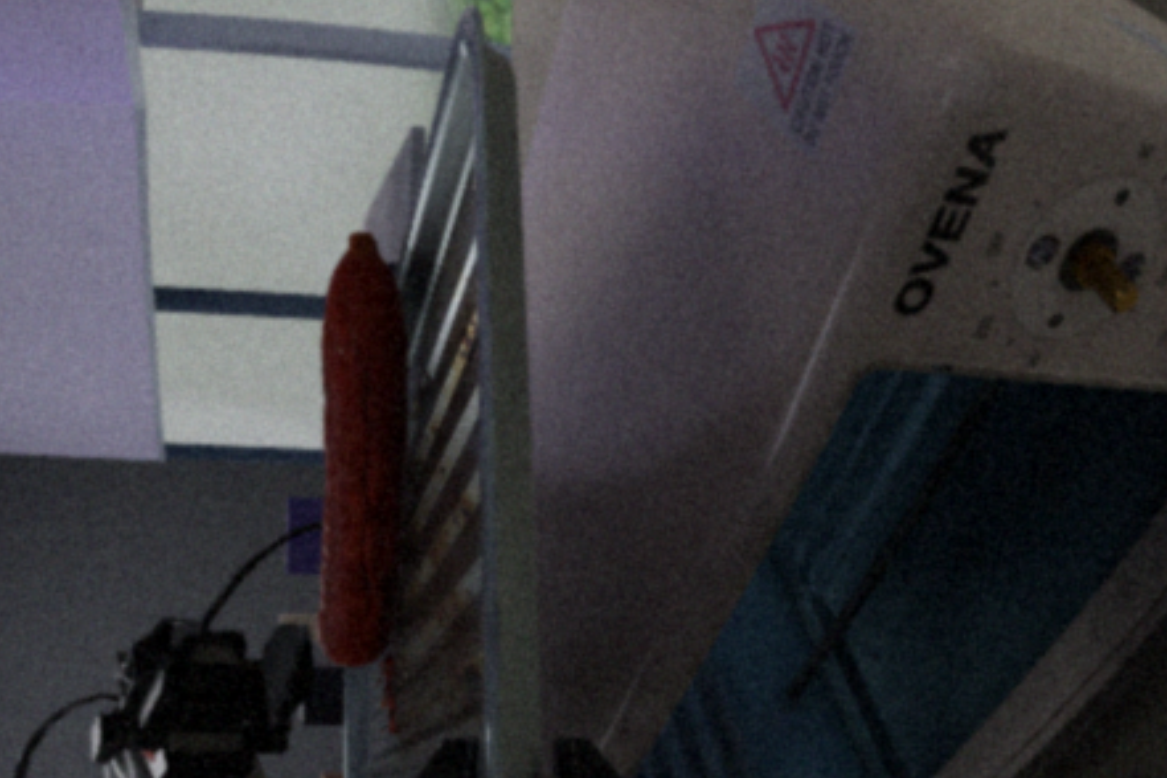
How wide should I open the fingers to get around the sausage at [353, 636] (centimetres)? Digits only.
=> 1.7
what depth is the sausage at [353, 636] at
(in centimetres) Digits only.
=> 21.5
